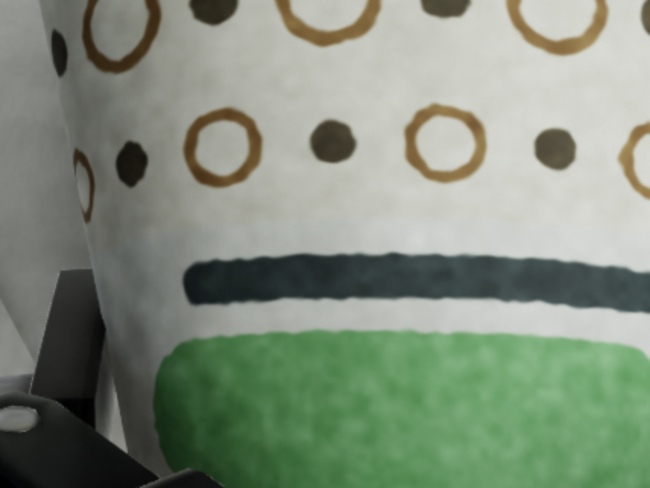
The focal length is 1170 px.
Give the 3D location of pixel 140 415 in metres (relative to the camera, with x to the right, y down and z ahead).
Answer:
(-0.021, 0.019, 0.129)

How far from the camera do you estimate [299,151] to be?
124 mm

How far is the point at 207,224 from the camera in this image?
0.124 m

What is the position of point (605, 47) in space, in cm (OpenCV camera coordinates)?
(3.0, -2.1, 13.2)

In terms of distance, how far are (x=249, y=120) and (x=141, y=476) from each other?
0.134 ft

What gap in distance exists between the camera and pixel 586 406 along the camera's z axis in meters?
0.124

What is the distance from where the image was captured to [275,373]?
0.399 feet

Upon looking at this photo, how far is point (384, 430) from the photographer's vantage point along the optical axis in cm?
12.0

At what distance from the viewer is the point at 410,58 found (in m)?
0.127

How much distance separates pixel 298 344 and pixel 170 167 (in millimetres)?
24

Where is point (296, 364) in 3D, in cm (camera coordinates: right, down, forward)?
(-0.3, 1.2, 12.1)

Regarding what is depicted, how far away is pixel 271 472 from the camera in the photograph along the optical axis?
12.0 centimetres

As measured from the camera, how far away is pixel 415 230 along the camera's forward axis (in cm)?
12.5

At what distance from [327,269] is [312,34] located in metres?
0.025

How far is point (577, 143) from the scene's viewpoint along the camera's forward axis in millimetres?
129
